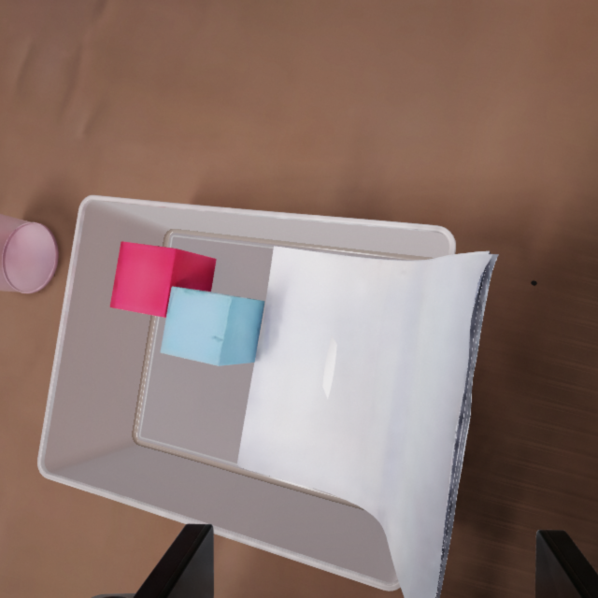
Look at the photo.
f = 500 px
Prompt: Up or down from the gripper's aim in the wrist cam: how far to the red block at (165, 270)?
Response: 0.093 m up.

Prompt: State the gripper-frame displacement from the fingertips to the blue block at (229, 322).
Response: 0.115 m to the left, 0.048 m up and 0.279 m forward.

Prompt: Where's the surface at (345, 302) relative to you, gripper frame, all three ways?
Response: 0.017 m to the left, 0.065 m up and 0.307 m forward.

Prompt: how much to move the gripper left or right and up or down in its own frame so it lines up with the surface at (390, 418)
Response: 0.020 m to the right and 0.027 m down.

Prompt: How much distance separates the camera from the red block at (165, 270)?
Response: 0.444 m.

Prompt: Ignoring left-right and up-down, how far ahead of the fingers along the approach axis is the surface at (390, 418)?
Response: 0.254 m.

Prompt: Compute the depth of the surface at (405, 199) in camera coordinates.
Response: 0.449 m.

